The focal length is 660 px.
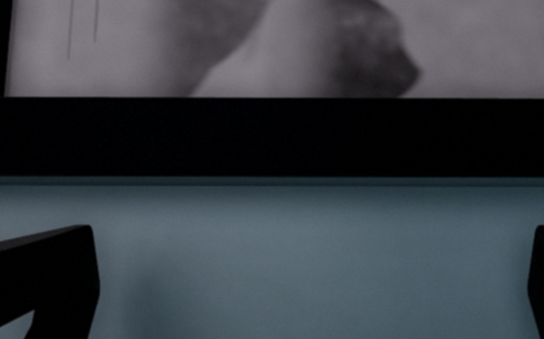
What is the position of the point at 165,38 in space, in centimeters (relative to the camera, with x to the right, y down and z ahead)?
(-2.1, -2.6, 13.3)

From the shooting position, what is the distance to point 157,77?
132 millimetres

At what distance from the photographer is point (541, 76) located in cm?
12.8

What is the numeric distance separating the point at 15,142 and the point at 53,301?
0.034m

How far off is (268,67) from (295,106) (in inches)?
0.44

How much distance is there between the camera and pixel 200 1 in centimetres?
13.4

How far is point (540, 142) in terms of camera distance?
0.122m

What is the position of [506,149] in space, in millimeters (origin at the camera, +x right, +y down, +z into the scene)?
(44, -4, 122)

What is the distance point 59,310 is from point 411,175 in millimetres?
65

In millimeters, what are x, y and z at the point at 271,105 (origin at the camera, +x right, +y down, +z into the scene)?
(0, -12, 125)

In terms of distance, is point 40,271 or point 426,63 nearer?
point 40,271

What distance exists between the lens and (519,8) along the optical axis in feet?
0.428

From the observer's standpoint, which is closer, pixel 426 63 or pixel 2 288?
pixel 2 288

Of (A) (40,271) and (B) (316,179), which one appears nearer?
(A) (40,271)

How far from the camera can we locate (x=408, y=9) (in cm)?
13.1

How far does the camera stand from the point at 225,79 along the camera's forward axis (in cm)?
13.1

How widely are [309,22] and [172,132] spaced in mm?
35

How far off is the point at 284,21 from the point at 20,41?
53 mm

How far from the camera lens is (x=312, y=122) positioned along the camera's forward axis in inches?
4.90

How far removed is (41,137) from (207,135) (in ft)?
0.103

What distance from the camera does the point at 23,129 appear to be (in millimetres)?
127
